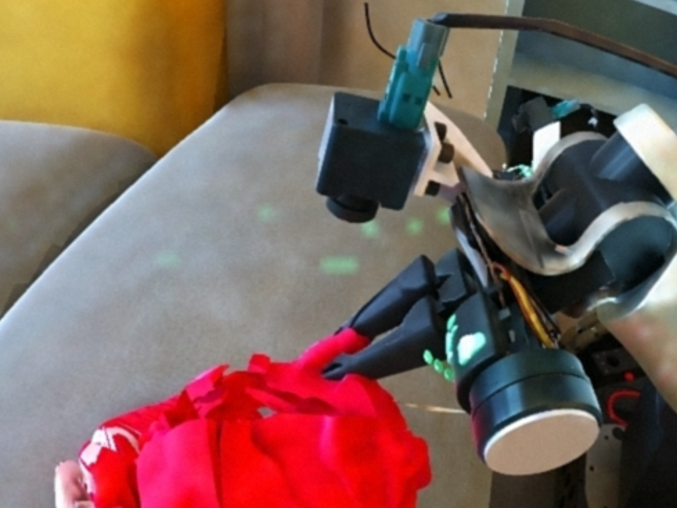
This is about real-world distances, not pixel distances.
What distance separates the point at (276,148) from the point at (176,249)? 261 mm
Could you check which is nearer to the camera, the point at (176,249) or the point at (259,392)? The point at (259,392)
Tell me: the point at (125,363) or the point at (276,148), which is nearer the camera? The point at (125,363)
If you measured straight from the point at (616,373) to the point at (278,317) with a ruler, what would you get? 587 mm
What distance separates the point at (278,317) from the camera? 487 mm
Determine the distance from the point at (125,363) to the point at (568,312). 376 mm
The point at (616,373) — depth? 749 mm
